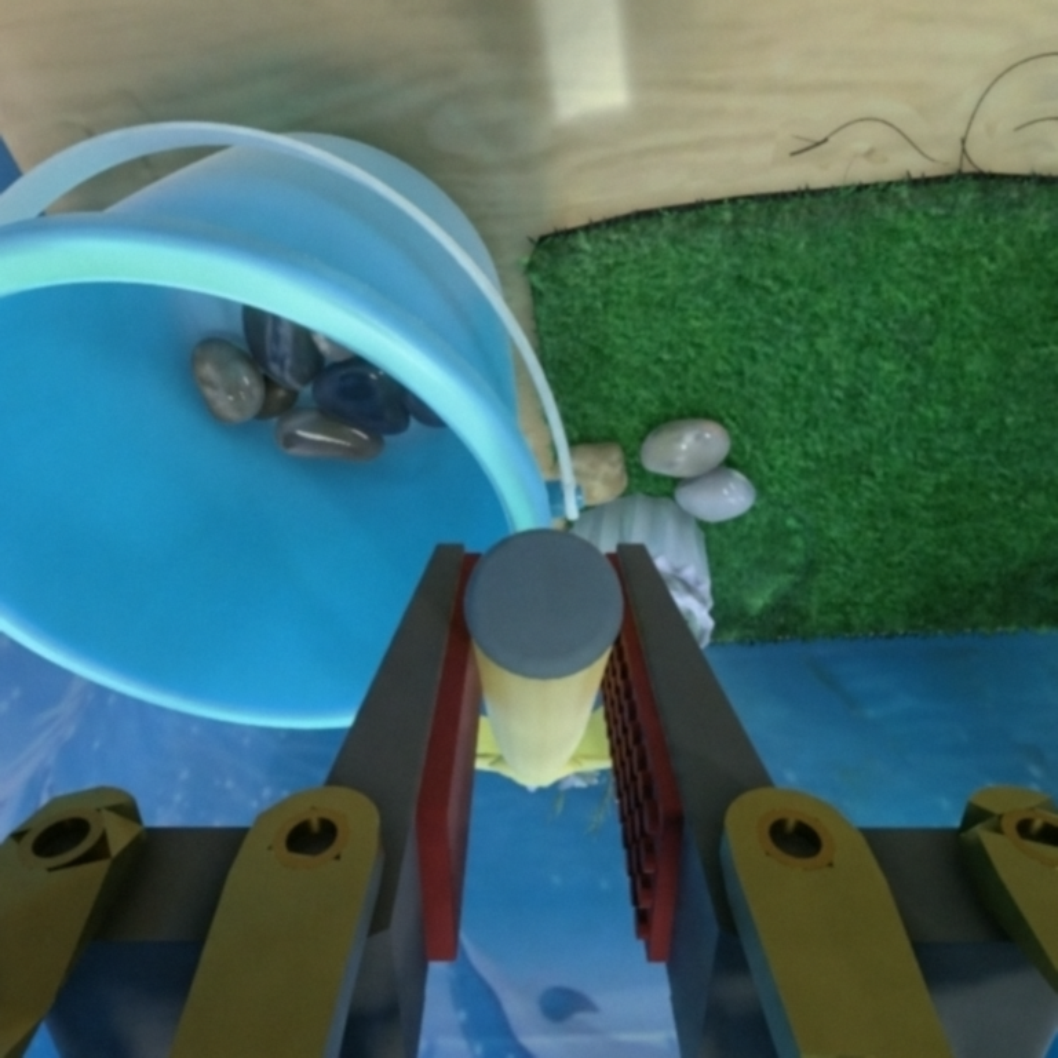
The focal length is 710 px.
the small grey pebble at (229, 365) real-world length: 45mm
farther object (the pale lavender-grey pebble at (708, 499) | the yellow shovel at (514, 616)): the pale lavender-grey pebble
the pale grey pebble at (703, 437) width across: 32mm
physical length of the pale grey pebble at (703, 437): 48mm
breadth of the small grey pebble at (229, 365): 32mm
